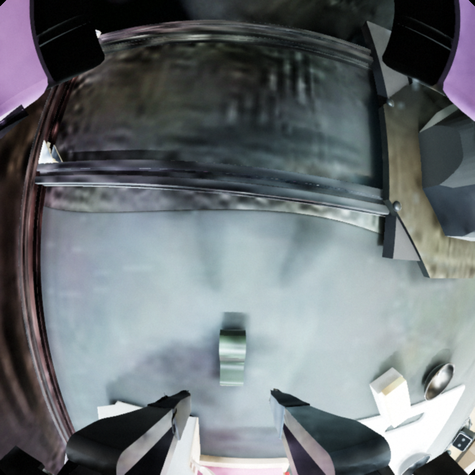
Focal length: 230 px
- Along the approach axis only, how far from the fingertips to the small dark bowl at (441, 376) in inches?
= 2.7
- Horizontal and vertical move so the jaws point at the spot at (141, 78) in inches?
= left 3.7, then up 9.9
- Looking through the wrist camera, do I go up or down to face the small dark bowl at (441, 376) head-on?
= down
